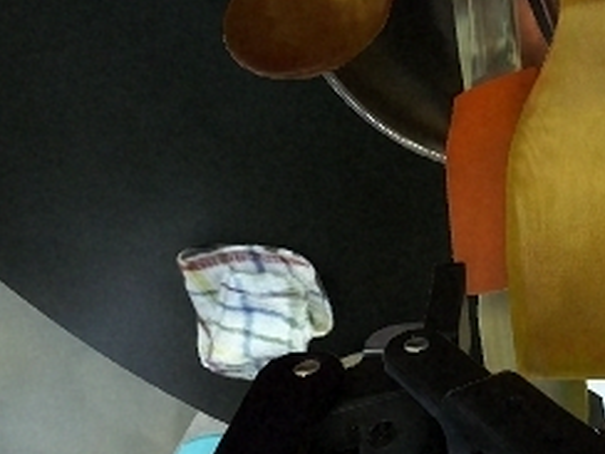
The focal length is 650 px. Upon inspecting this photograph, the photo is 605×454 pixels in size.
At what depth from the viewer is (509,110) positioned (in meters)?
0.215

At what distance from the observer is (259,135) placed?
0.521 meters

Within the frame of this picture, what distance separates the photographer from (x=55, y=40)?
1.780ft

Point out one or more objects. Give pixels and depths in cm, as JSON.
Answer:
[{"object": "wide wooden spatula", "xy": [593, 117], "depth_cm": 17.3}, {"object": "brown wooden spoon", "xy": [335, 16], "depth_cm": 23.8}]

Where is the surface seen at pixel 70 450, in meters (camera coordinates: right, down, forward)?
(-0.282, 0.307, 0.987)

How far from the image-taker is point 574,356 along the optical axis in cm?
14.7

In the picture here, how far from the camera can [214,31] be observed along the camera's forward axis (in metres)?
0.477

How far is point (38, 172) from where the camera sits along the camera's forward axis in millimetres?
655

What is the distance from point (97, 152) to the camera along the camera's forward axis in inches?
23.88

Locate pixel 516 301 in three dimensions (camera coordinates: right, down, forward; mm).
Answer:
(56, 19, 159)

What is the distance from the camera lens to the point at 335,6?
23.9cm
